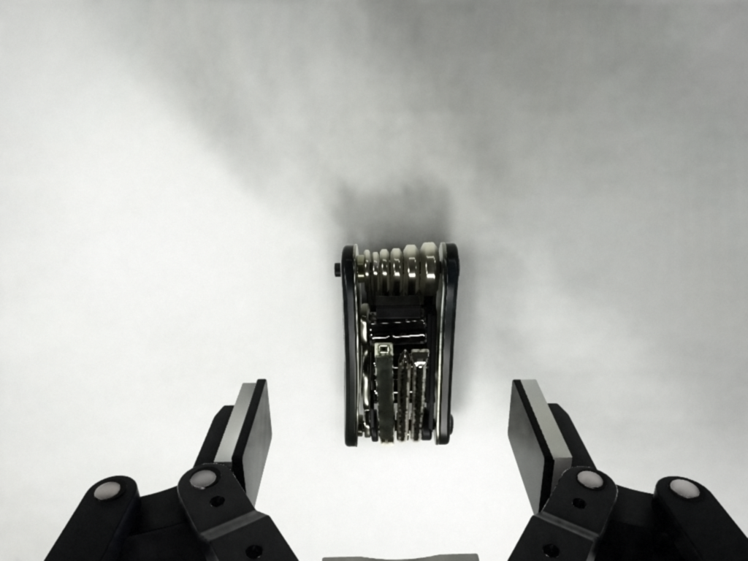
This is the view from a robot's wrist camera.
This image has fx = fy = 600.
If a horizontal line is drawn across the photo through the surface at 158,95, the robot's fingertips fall below it.
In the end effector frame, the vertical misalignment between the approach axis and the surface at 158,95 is 8.4 centimetres up.
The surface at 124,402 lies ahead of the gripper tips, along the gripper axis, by 6.1 centimetres.
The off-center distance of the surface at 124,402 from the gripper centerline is 11.5 centimetres left.
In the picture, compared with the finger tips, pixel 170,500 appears lower.
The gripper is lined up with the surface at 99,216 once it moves 11.2 centimetres left and 3.9 centimetres up.
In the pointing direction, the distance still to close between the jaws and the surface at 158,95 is 6.1 centimetres.
